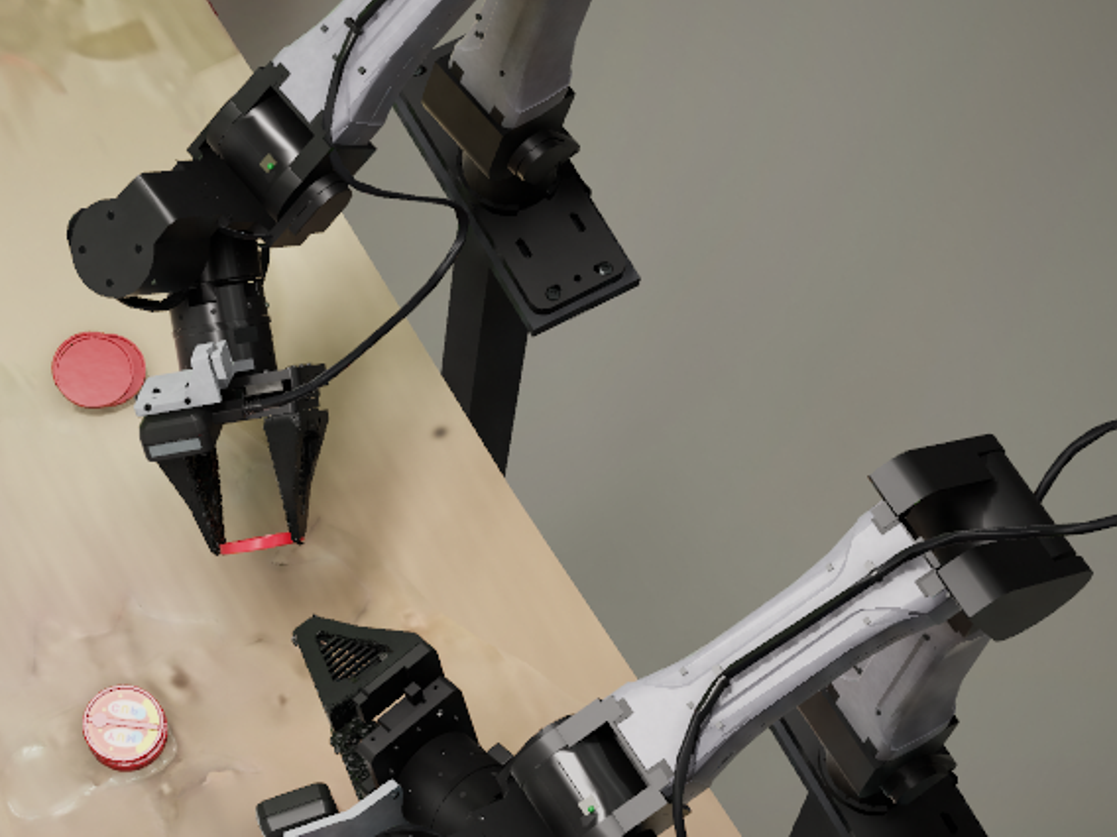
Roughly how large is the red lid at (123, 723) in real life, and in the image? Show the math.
Actual span ≈ 4.9 cm
Endpoints: (86, 742), (159, 706)
Apparent span = sqrt((159 - 86)^2 + (742 - 706)^2) = 81 px
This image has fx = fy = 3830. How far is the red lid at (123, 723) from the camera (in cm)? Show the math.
Distance = focal length * actual span / apparent span = 3830 * 4.9 / 81 = 231.7 cm
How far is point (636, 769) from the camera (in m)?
1.983
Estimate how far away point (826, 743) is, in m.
2.242
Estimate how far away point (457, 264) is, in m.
2.645
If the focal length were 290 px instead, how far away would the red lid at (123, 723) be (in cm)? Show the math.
Distance = focal length * actual span / apparent span = 290 * 4.9 / 81 = 17.5 cm
